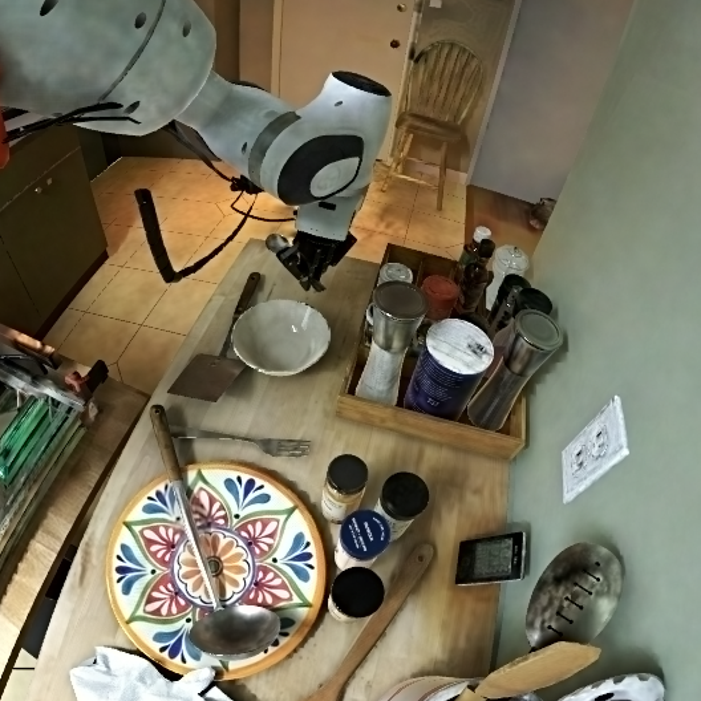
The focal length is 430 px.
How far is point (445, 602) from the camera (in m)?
0.478
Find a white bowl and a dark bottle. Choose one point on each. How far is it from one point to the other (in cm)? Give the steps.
White bowl: pixel (283, 336), depth ≈ 67.1 cm
Dark bottle: pixel (466, 302), depth ≈ 71.1 cm
Offset across the image ≈ 31.1 cm
Depth offset = 71.1 - 67.1 = 4.0 cm
Straight-line distance = √(offset across the image² + depth offset²) = √(31.1² + 4.0²) = 31.4 cm
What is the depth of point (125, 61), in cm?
15.2
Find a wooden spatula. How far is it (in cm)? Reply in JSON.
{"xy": [505, 683], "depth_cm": 24.3}
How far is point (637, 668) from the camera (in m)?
0.213
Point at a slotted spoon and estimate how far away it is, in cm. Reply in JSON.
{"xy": [582, 572], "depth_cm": 26.9}
